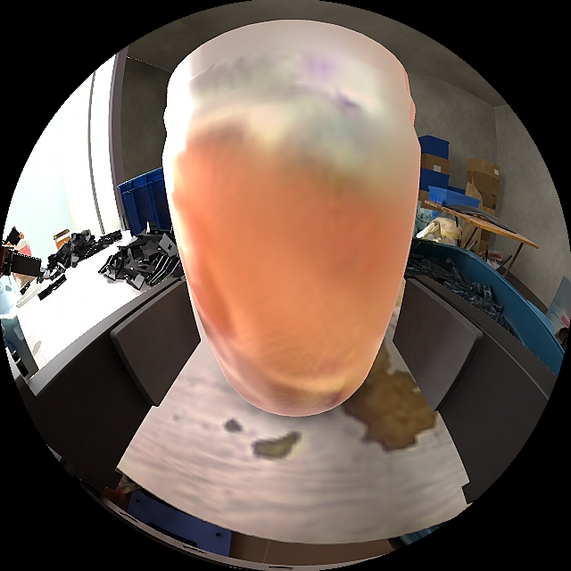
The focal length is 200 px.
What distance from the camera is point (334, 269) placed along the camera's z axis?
0.03 metres

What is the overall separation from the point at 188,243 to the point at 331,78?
0.137 feet

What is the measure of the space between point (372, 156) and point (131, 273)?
24.0 centimetres

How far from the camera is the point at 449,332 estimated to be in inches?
1.42

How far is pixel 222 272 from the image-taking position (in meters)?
0.04

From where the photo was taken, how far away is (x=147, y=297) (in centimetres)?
4.9

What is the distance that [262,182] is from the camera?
0.03 metres

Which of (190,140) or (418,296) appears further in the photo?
(418,296)

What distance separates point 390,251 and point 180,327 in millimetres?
66

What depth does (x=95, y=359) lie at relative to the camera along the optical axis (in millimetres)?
27

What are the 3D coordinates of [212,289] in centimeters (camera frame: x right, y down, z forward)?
(-1.6, 0.1, 4.1)

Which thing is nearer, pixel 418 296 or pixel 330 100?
pixel 330 100

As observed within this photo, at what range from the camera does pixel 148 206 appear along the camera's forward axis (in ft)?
0.89

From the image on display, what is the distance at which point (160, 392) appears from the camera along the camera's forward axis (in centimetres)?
4.4

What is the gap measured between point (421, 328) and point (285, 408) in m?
0.05

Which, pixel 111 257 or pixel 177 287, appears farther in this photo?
pixel 111 257

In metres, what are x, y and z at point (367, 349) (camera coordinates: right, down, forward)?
(0.024, 0.018, 0.052)
